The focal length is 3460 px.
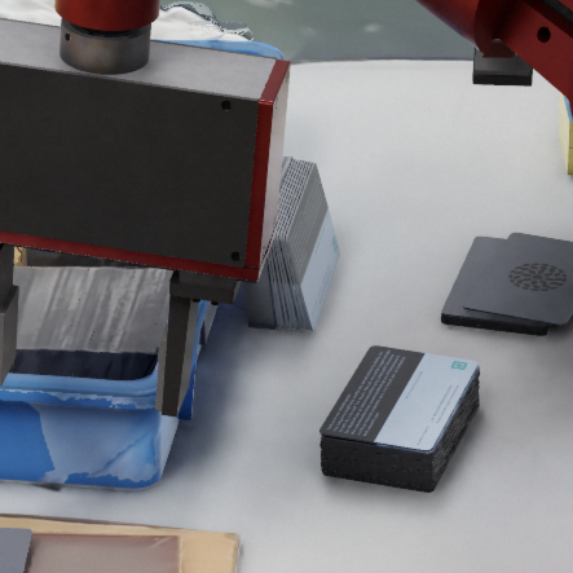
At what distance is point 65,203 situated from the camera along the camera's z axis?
1436mm

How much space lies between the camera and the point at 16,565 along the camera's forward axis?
4.980ft

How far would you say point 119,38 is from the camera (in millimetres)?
1405

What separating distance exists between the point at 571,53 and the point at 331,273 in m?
0.510

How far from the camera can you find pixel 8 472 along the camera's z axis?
1.601 m

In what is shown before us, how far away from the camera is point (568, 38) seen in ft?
4.191

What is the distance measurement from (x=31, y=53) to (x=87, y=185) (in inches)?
2.32

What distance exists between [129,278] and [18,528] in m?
0.166

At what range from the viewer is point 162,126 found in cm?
141.1

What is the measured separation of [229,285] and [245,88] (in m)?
0.088

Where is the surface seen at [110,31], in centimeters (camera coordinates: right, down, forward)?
(-7.2, -10.4, 140.8)

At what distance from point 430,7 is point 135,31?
17.6 cm

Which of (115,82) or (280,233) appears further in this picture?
(280,233)

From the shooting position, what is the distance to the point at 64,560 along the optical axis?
153.1 cm

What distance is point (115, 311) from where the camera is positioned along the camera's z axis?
1.631 meters

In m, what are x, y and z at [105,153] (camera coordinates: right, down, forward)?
(-0.074, -0.055, 1.422)

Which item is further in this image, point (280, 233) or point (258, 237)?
point (280, 233)

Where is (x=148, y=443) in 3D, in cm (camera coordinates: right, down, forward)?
(-6.3, 7.2, 158.4)

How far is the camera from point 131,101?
1.409 m

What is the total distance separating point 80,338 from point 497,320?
231 millimetres
